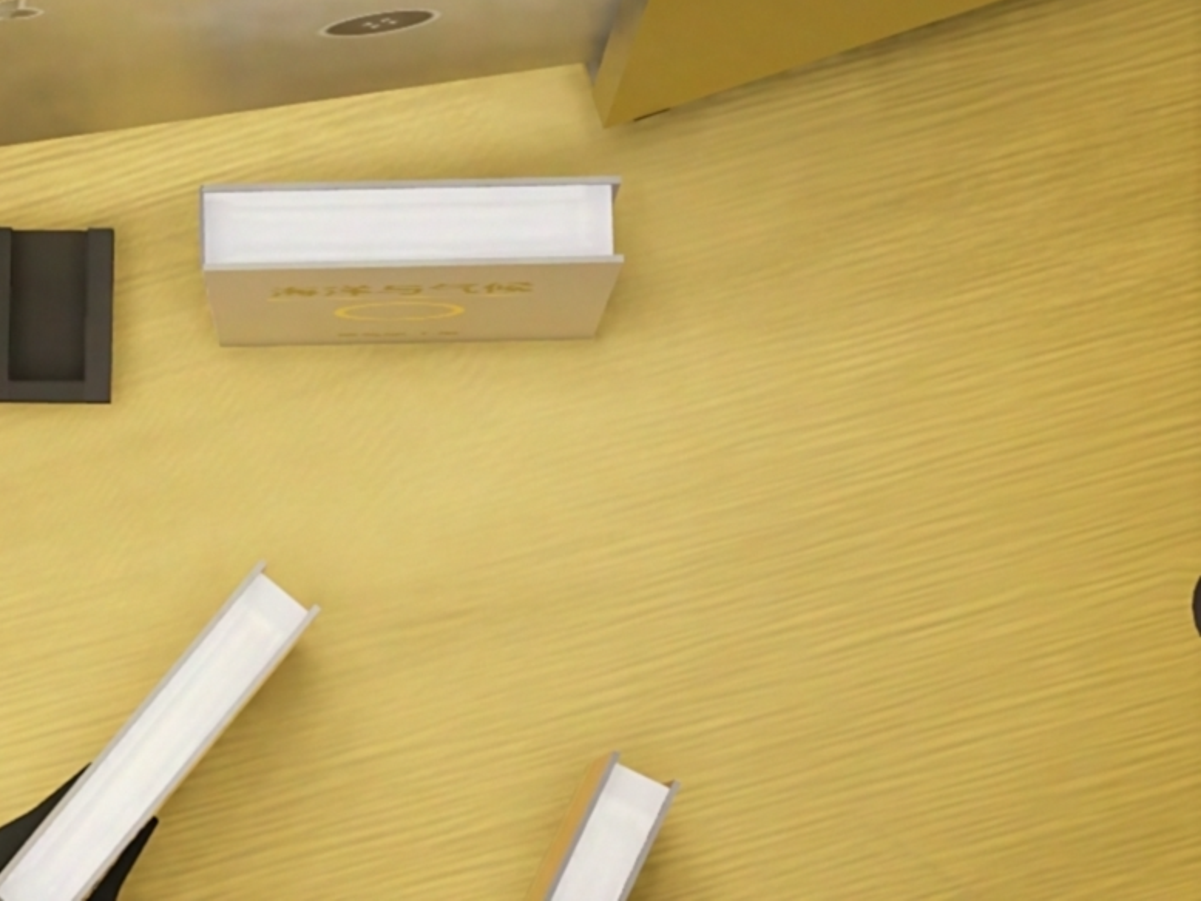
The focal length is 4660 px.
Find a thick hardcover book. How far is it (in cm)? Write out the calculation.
Position in the image: (365, 244)
Edge pixels: (200, 266), (623, 257)
Apparent size = sqrt((623 - 200)**2 + (266 - 257)**2) = 423 px
True size ~ 16.7 cm
Depth = focal length * true size / apparent size = 4660 * 16.7 / 423 = 184.0 cm
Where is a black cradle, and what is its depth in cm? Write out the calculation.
Position in the image: (50, 304)
Edge pixels: (46, 404), (49, 230)
Apparent size = sqrt((49 - 46)**2 + (404 - 230)**2) = 174 px
True size ~ 8.0 cm
Depth = focal length * true size / apparent size = 4660 * 8.0 / 174 = 214.3 cm
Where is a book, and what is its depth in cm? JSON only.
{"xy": [610, 855], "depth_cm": 182.5}
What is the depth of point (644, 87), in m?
1.904
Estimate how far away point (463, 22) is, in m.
1.833
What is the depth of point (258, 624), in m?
1.810
